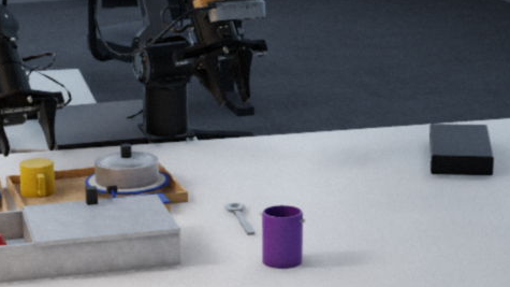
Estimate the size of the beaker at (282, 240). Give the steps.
Physical span ~ 8.1 cm
Edges: (282, 205), (282, 268)
Span in pixels = 268 - 205 = 63 px
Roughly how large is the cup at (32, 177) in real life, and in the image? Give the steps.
Physical span ~ 4.9 cm
Edges: (20, 177), (54, 177)
Span in pixels = 54 - 20 = 34 px
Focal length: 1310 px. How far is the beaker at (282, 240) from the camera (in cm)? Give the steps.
Distance = focal length * physical span / span in pixels = 1310 * 8.1 / 63 = 168.4 cm
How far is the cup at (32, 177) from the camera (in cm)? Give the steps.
Distance = focal length * physical span / span in pixels = 1310 * 4.9 / 34 = 188.8 cm
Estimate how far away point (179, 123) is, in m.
2.171
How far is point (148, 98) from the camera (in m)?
2.164
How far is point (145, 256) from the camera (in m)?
1.623
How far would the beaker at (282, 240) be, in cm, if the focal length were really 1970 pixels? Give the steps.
Distance = focal length * physical span / span in pixels = 1970 * 8.1 / 63 = 253.3 cm
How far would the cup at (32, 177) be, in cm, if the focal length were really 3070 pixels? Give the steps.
Distance = focal length * physical span / span in pixels = 3070 * 4.9 / 34 = 442.4 cm
